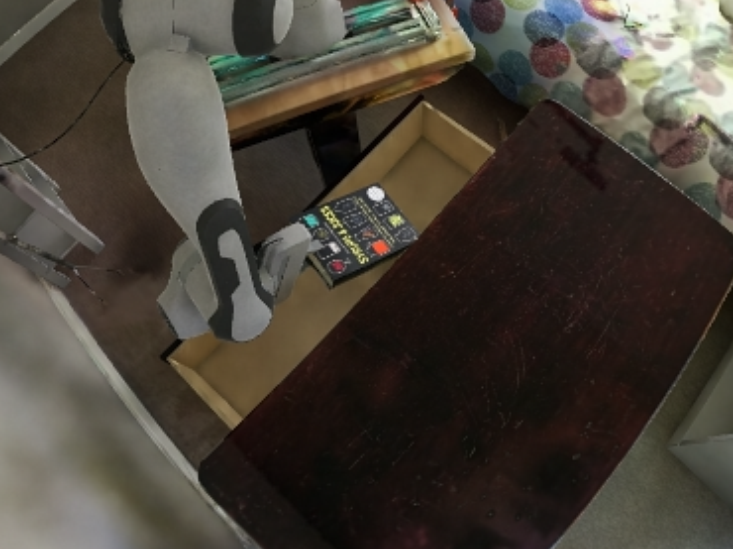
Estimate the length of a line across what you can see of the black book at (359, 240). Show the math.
Physical size ≈ 15.3 cm
Opposite edges: (338, 198), (374, 269)
Size in the image = √((374 - 338)² + (269 - 198)²) = 80 px
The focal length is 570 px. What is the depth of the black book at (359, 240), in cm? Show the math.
Depth = focal length × physical size / size in the image = 570 × 15.3 / 80 = 109.0 cm
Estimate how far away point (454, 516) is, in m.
0.74
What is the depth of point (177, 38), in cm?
54.8
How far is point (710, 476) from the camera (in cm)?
123.9
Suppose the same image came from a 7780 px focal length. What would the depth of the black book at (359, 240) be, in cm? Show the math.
Depth = focal length × physical size / size in the image = 7780 × 15.3 / 80 = 1487.9 cm
